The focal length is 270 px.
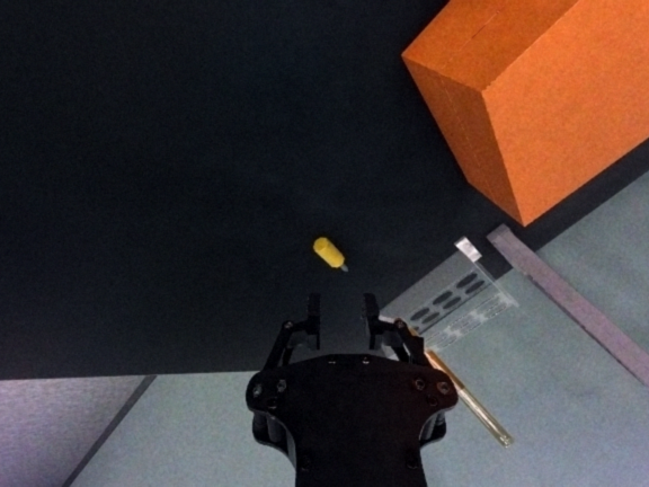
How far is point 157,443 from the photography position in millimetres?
1314

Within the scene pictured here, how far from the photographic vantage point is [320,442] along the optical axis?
97 mm

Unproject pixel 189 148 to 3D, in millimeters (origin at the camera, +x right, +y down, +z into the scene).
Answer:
(-74, -53, 152)

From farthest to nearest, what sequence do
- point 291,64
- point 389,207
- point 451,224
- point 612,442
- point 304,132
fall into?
point 612,442, point 451,224, point 389,207, point 304,132, point 291,64

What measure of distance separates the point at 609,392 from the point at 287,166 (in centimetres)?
49.9

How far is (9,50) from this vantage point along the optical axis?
0.350ft

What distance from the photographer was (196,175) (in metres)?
0.164

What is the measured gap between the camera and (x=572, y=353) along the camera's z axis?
15.06 inches

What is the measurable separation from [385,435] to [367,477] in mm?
15

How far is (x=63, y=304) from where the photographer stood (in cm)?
19.8

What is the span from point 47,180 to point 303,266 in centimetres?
17.7

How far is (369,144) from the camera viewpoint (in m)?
0.189

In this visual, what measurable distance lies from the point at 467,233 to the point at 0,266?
1.291ft

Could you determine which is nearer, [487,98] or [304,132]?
[487,98]

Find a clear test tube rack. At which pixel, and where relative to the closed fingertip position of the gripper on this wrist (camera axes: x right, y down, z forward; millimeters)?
[465,267], offset (175, -11, 172)

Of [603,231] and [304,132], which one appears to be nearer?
[304,132]

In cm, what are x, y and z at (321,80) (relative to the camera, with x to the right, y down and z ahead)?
(-0.1, -9.0, 15.0)

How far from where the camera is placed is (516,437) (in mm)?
401
